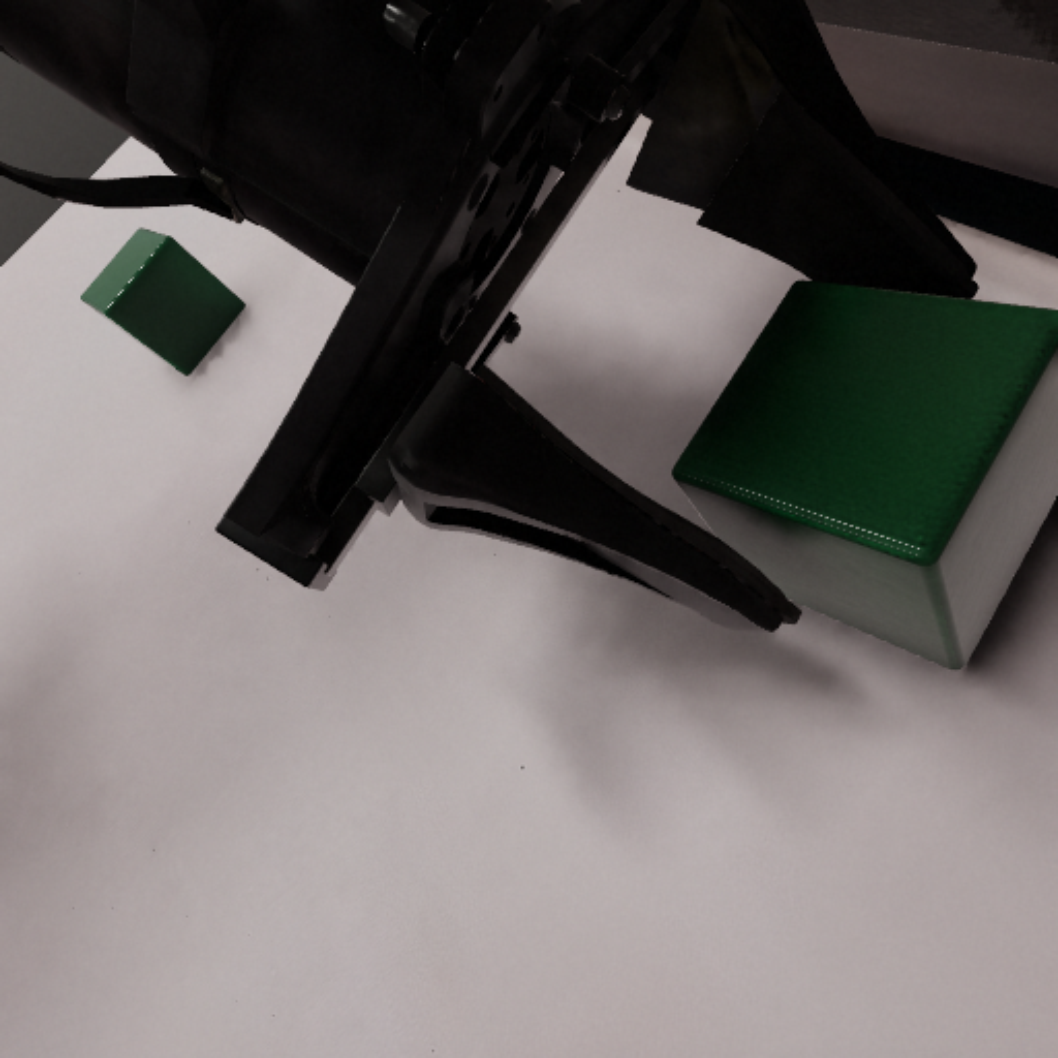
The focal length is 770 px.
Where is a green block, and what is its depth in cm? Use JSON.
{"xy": [848, 432], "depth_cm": 12.9}
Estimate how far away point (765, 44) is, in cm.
13.3
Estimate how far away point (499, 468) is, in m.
0.119
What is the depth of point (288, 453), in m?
0.126
